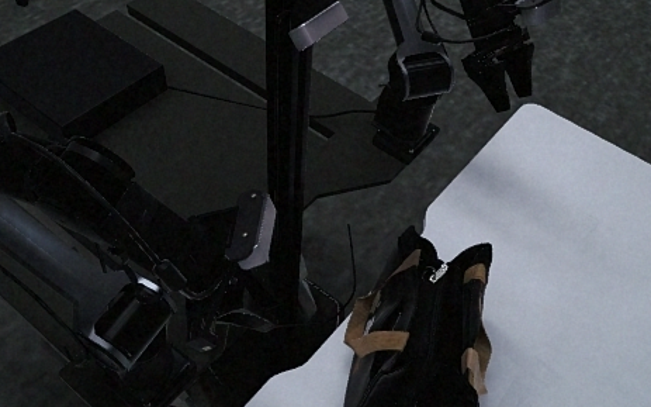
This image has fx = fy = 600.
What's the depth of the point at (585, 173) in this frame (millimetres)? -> 1140 millimeters
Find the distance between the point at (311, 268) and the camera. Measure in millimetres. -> 1846 millimeters
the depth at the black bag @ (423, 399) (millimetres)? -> 719 millimeters
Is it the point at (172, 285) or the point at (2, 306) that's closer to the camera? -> the point at (172, 285)
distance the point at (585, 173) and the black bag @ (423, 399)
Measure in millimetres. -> 638 millimeters
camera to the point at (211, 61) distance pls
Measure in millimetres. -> 1286 millimeters
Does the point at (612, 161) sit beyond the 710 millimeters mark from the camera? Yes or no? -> yes
